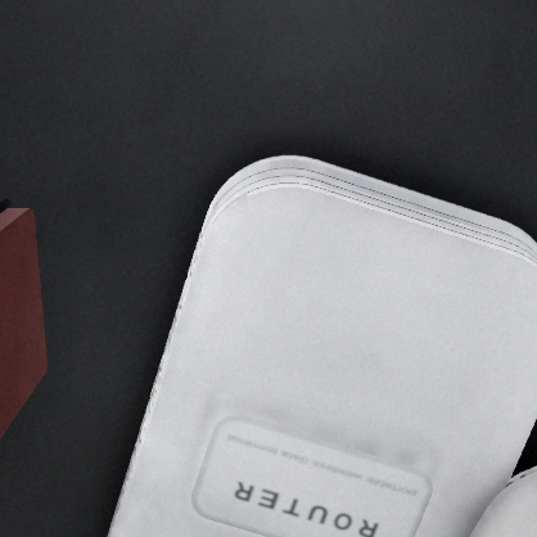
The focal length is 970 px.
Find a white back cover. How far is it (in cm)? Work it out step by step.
Pixel: (276, 365)
Edge pixels: (167, 356), (516, 464)
Size in the image = √((516 - 167)² + (464 - 356)²) = 365 px
Physical size ≈ 6.3 cm
Distance = focal length · physical size / size in the image = 970 · 6.3 / 365 = 16.7 cm
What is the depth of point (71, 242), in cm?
17.4
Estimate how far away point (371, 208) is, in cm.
15.6
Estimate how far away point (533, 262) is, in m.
0.158
